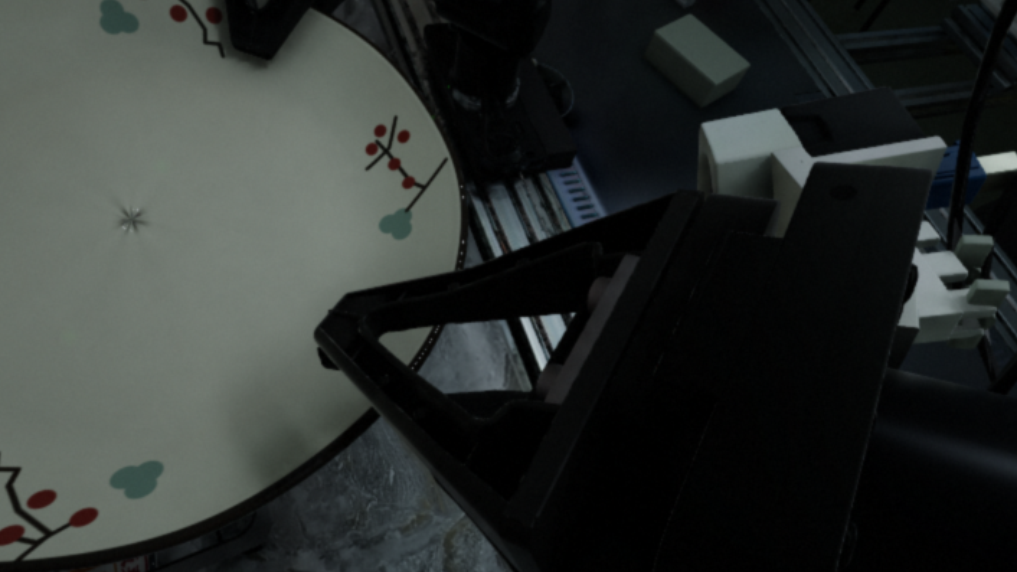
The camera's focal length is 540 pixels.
the pale box @ 710,69 len (cm): 11.1
the pale box @ 710,69 measured width (cm): 7.4
depth at the pale box @ 710,69 (cm): 61.0
